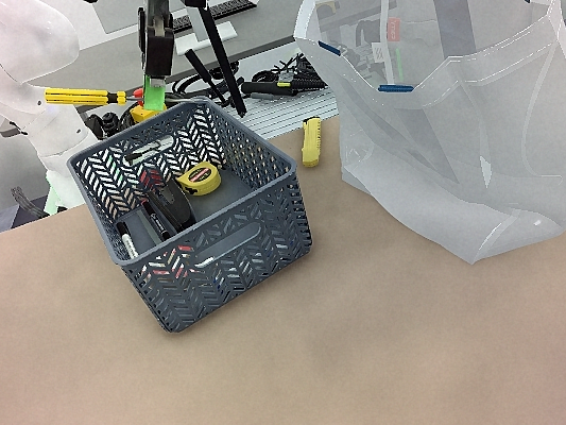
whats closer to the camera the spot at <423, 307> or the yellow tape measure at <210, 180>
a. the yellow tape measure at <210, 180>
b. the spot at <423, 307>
b. the spot at <423, 307>
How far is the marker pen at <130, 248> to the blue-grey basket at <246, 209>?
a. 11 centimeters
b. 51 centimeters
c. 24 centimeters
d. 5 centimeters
c. 24 centimeters
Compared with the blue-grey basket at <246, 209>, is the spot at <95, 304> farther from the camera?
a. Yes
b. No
a. Yes
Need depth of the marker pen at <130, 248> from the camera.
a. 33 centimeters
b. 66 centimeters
b. 66 centimeters
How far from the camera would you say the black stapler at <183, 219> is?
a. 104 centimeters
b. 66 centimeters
b. 66 centimeters
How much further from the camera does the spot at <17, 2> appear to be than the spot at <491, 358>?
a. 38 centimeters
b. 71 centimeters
a. 38 centimeters
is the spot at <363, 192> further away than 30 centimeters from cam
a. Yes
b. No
a. Yes
